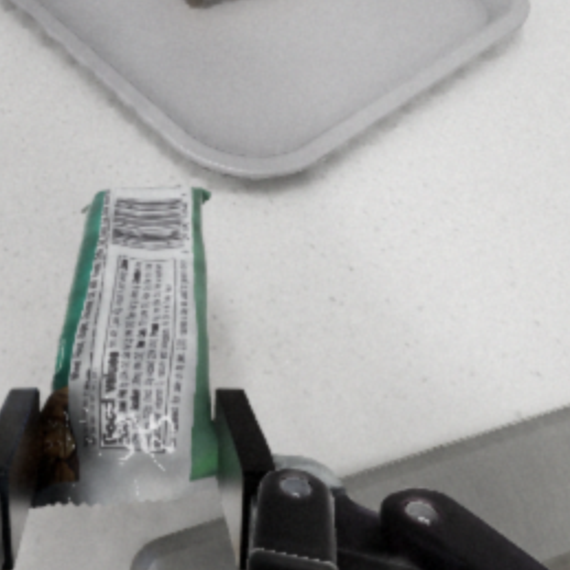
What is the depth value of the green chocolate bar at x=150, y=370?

5.4 in.

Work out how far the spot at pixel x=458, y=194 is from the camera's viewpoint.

13.5 in.

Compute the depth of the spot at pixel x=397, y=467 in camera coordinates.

9.8 in.

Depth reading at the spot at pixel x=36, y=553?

7.6 in.

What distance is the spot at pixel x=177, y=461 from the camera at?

5.2 in.

